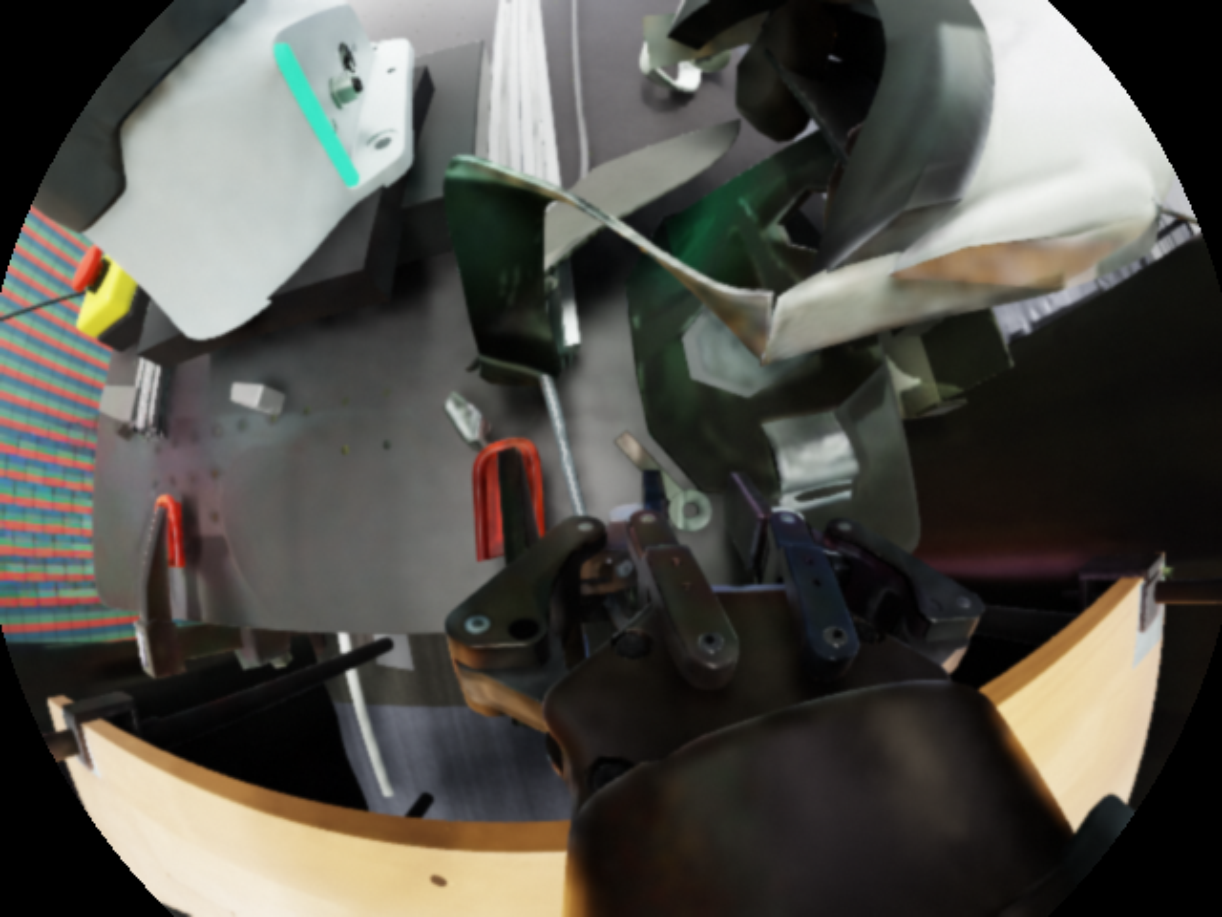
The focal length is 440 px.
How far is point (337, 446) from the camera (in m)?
0.190
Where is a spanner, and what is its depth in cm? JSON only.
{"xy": [640, 459], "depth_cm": 18.7}
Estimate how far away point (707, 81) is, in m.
0.244
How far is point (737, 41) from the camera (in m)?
0.130
